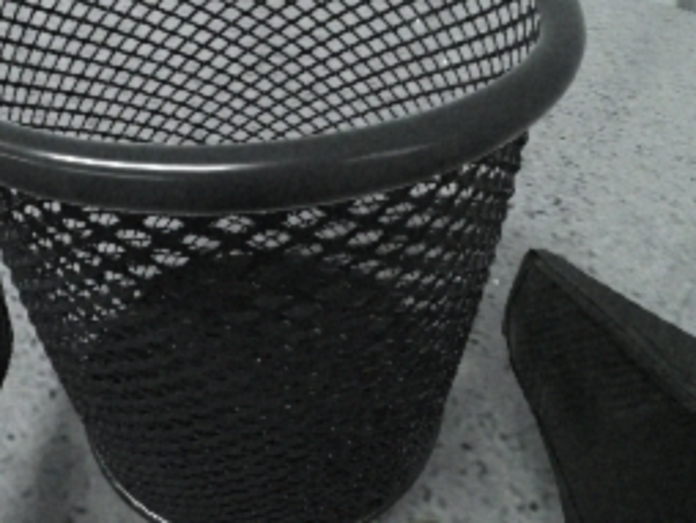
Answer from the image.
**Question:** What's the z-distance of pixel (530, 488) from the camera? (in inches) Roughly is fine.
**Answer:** Roughly 5 inches from the viewpoint.

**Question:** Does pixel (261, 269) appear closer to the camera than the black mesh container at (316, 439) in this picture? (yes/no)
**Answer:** No.

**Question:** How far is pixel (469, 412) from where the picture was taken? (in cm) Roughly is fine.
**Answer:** 15 centimetres.

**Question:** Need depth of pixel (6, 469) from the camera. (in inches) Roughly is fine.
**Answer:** 5 inches or so.

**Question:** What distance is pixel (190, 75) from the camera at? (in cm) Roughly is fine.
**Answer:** It's about 13 centimetres away.

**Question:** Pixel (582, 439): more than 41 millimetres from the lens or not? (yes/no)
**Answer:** Yes.

